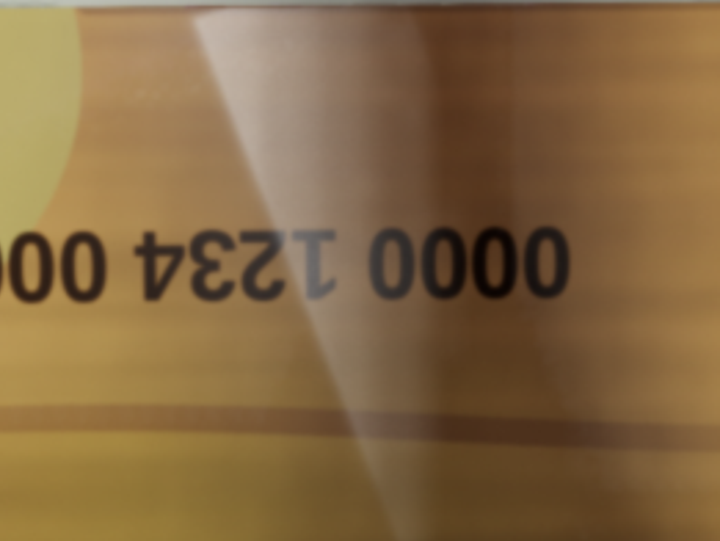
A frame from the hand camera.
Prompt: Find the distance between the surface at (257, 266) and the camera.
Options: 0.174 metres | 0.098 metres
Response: 0.098 metres

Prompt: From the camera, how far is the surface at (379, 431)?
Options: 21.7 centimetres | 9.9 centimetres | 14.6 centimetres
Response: 9.9 centimetres

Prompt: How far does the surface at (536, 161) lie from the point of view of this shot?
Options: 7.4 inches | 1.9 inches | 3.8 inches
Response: 3.8 inches

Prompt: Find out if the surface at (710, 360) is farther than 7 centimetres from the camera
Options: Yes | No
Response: Yes

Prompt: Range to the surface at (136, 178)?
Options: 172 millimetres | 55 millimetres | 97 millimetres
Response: 97 millimetres

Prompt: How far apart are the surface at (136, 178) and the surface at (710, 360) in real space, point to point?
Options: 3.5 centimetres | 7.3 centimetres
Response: 3.5 centimetres

